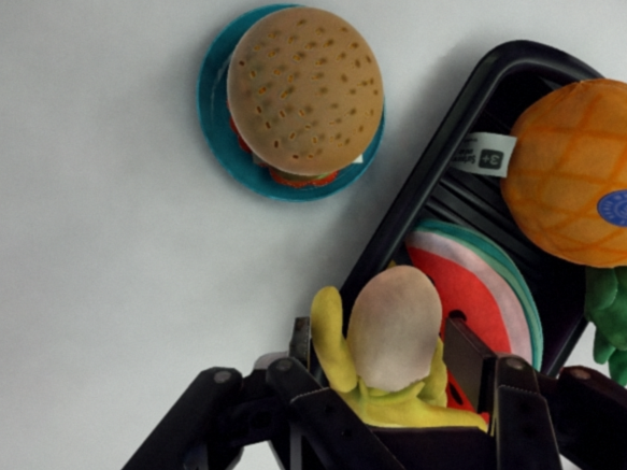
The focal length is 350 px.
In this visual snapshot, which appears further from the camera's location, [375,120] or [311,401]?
[375,120]

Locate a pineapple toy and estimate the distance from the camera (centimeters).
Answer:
(564, 158), 14.8 centimeters

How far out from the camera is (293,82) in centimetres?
12.8

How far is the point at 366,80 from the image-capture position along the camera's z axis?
0.135 metres

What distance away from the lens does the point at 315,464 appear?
0.301 ft

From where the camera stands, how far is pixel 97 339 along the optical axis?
7.78 inches

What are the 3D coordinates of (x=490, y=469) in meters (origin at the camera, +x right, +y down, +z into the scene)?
(0.040, 0.052, 0.077)

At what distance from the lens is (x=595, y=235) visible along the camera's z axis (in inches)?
6.18

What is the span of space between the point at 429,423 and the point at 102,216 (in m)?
0.189

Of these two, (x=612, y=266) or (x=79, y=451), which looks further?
(x=79, y=451)

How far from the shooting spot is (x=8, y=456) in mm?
200

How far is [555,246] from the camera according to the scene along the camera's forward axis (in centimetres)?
18.0

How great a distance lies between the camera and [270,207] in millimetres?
201

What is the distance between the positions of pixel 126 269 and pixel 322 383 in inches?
4.71

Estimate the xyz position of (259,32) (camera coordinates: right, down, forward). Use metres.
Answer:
(-0.020, -0.075, 0.130)

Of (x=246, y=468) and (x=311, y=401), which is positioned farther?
(x=246, y=468)

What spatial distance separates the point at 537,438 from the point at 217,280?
16.4 centimetres

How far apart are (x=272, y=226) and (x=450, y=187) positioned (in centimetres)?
11.0

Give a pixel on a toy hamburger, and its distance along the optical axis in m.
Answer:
(297, 126), 0.133 m
